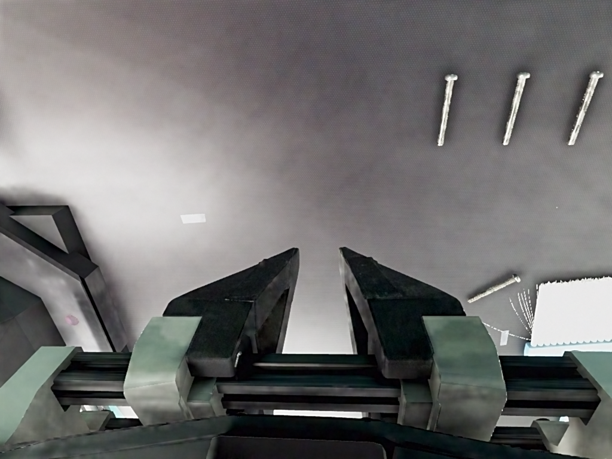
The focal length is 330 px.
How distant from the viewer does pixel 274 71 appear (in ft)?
0.676

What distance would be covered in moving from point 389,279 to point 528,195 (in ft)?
0.610

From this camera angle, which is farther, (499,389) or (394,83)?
(394,83)

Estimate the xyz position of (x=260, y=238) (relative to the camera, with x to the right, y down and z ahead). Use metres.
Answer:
(-0.036, 0.007, 0.265)

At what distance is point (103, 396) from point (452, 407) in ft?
0.280

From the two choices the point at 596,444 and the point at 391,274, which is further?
the point at 391,274

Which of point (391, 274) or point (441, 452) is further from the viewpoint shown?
point (391, 274)

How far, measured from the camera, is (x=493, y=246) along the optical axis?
255mm

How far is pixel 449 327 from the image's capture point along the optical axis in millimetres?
80

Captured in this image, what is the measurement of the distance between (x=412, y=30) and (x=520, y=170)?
119 millimetres

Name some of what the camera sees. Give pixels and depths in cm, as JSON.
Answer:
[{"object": "silver screw", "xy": [513, 108], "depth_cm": 20.3}]

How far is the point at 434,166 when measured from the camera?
228 millimetres

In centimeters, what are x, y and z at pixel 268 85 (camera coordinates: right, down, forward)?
(-2.4, -9.2, 21.0)

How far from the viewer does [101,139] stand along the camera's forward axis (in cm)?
23.4

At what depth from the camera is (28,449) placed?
0.210 ft

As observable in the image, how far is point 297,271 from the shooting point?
0.533 feet

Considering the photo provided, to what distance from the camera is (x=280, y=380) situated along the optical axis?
80mm

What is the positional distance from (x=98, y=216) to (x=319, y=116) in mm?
191
